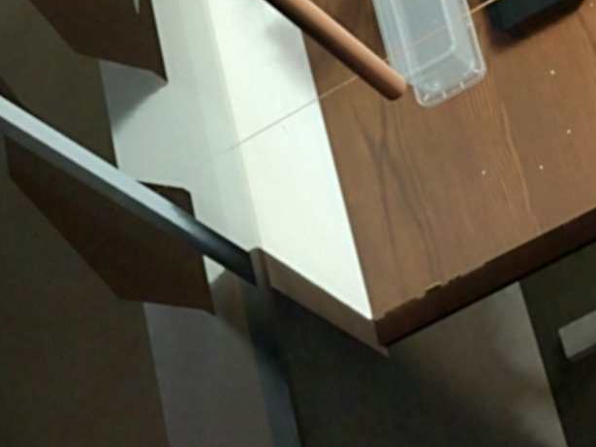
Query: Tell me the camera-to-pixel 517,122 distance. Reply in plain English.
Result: Looks like 13.0 feet.
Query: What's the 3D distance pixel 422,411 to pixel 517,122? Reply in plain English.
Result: Looks like 1.8 feet.
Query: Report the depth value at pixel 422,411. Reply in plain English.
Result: About 13.1 feet from the camera.
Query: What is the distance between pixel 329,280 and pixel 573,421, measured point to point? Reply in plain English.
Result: It's about 2.9 feet.
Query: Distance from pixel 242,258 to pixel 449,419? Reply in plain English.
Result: 2.0 feet
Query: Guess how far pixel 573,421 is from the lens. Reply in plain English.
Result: About 14.9 feet.
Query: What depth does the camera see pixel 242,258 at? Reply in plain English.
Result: Around 12.1 feet.
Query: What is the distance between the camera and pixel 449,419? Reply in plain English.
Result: Estimated at 13.4 feet.
